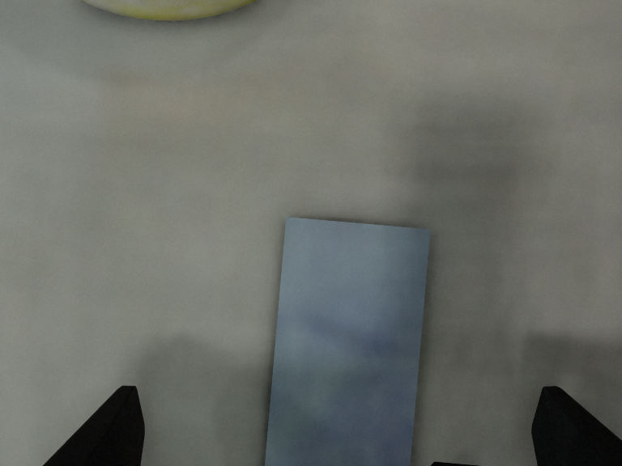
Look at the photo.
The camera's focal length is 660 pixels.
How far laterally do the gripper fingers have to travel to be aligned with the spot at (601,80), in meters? 0.065 meters to the right, approximately.
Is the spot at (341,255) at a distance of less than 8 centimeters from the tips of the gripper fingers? Yes.
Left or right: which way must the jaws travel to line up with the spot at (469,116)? Pretty sure it's right.
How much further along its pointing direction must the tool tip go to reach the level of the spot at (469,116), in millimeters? About 57 millimeters, forward only.
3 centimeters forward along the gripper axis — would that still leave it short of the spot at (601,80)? Yes.
